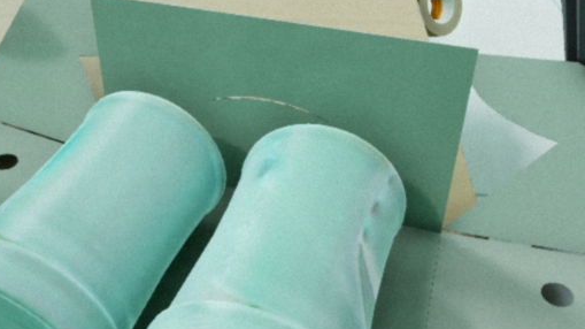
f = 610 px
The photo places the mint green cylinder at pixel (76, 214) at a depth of 15 cm.
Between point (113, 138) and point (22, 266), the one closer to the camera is point (22, 266).
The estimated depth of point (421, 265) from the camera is 19 cm.
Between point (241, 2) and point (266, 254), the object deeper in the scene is point (241, 2).
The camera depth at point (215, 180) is 19 cm.
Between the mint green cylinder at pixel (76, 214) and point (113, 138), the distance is 3 cm.
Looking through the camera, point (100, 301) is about 14 cm away.
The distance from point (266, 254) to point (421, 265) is 8 cm.
